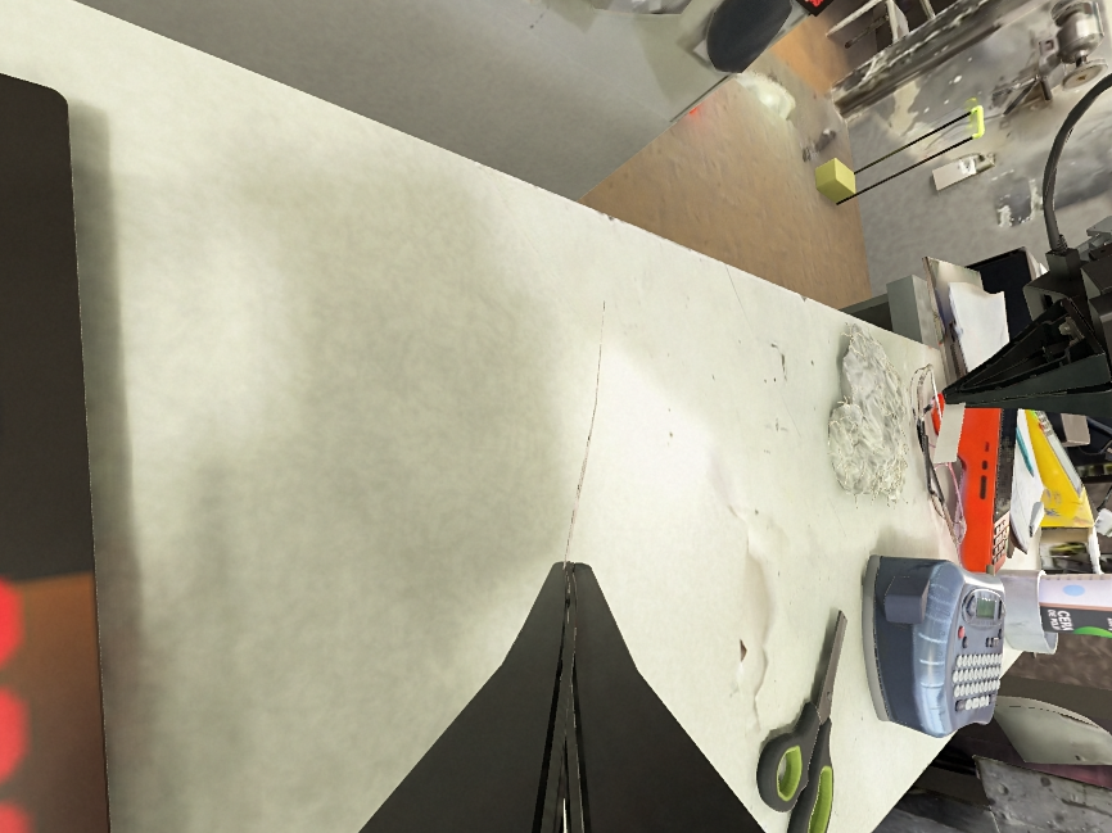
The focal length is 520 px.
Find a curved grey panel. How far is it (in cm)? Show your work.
Pixel: (1071, 743)
Endpoints: (1054, 763), (1060, 707)
Apparent size = sqrt((1060 - 1054)**2 + (763 - 707)**2) = 56 px
Physical size ~ 6.1 cm
Distance from the camera = focal length * physical size / apparent size = 520 * 6.1 / 56 = 56.6 cm
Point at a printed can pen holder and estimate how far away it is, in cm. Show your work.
Pixel: (1085, 594)
Endpoints: (1084, 574), (1084, 633)
Apparent size = 633 - 574 = 59 px
Physical size ~ 6.0 cm
Distance from the camera = focal length * physical size / apparent size = 520 * 6.0 / 59 = 52.9 cm
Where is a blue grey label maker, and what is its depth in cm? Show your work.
Pixel: (931, 616)
Endpoints: (927, 735), (936, 558)
Apparent size = sqrt((936 - 927)**2 + (735 - 558)**2) = 177 px
Physical size ~ 11.7 cm
Distance from the camera = focal length * physical size / apparent size = 520 * 11.7 / 177 = 34.4 cm
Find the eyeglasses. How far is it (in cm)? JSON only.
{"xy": [925, 444], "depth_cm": 47.8}
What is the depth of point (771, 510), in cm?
31.7
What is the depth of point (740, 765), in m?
0.27
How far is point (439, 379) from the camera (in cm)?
18.7
